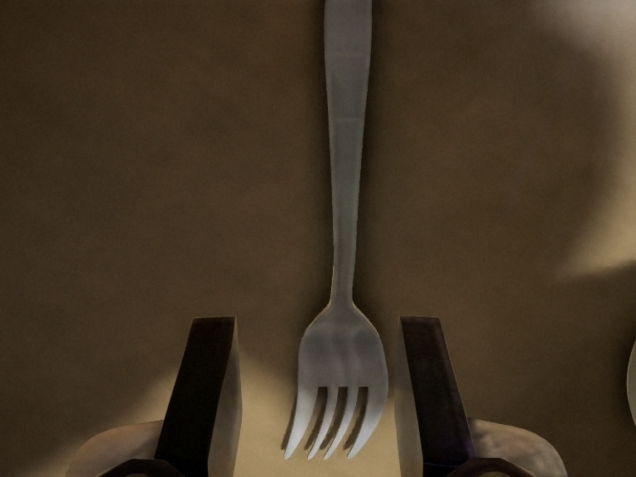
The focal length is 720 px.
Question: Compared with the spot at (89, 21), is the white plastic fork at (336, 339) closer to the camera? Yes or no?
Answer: no

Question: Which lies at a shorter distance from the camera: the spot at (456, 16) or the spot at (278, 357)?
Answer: the spot at (456, 16)

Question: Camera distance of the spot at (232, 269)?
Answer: 19.4 cm

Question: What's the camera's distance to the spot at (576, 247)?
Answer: 19.2 cm

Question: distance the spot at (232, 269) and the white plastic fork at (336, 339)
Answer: 3.5 cm

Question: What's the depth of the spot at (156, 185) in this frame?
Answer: 18.4 cm

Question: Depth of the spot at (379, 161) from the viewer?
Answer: 18.2 cm

